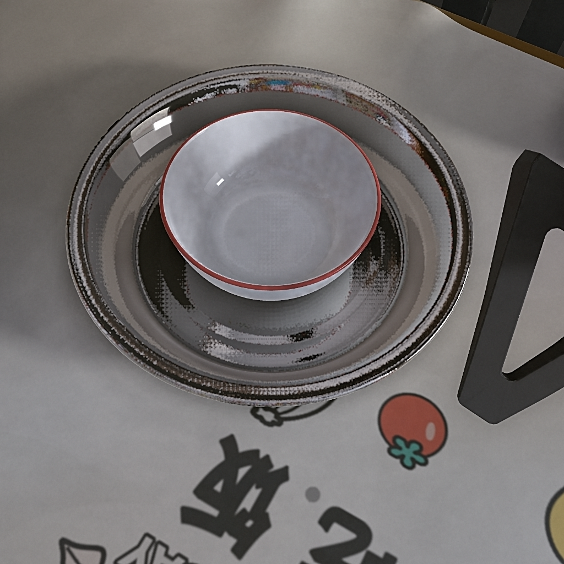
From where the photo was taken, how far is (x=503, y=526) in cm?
21.9

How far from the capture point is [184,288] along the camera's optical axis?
25.7 centimetres

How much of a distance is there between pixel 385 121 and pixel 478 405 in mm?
138

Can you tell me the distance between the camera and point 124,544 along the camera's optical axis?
0.699ft

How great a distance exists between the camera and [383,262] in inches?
10.49

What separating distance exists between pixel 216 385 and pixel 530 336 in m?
0.131

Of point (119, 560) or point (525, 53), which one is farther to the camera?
point (525, 53)

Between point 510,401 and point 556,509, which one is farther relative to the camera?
point 556,509

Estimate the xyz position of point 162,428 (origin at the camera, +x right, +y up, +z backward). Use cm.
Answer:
(-4.5, -5.5, -23.2)

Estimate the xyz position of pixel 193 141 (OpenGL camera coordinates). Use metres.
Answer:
(-0.036, 0.057, -0.251)

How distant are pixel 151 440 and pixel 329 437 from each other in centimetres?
6.6

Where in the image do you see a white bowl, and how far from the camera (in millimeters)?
(248, 196), 274 millimeters

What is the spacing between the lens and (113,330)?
8.68 inches

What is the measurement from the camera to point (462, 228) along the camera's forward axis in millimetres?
245

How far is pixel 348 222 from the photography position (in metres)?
0.261

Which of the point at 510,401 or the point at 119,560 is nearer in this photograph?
the point at 510,401

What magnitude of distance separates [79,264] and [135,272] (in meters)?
0.032

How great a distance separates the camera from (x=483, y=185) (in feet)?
0.950
